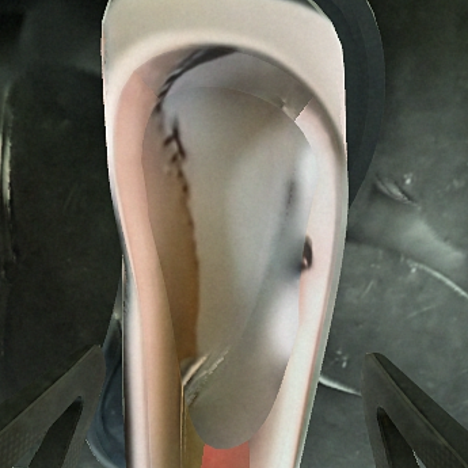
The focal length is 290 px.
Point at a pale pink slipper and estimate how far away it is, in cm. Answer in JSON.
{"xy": [219, 159], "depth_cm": 11.5}
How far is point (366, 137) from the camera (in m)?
0.121
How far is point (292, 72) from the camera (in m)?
0.080
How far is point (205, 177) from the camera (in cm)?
11.7
